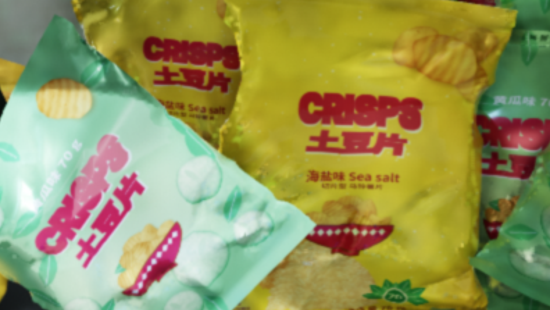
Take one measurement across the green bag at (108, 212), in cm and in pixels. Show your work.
True size: about 14.1 cm
Opposite edges: (35, 302), (183, 122)
Size in the image = sqrt((183 - 35)^2 + (302 - 122)^2) = 233 px
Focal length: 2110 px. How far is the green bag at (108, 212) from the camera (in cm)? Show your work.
Depth = focal length * true size / size in the image = 2110 * 14.1 / 233 = 127.7 cm
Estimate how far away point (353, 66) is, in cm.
129.0
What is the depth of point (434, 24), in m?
1.302
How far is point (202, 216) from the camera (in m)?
1.225
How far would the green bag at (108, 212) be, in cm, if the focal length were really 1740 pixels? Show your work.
Depth = focal length * true size / size in the image = 1740 * 14.1 / 233 = 105.3 cm
